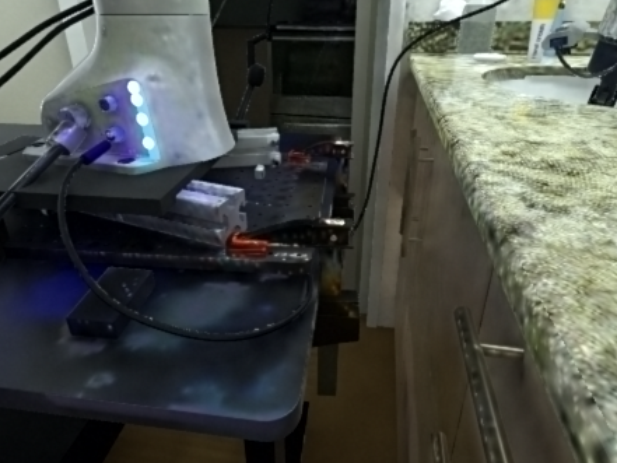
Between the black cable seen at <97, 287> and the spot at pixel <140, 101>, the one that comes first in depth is the black cable seen at <97, 287>.
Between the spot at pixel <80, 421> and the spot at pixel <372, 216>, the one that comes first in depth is the spot at pixel <80, 421>.
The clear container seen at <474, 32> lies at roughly 93.3 centimeters from the camera.
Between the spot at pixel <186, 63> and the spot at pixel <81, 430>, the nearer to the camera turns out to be the spot at pixel <186, 63>.
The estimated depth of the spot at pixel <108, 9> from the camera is 36.1 centimeters.
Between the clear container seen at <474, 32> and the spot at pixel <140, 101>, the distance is 85.0 centimeters.
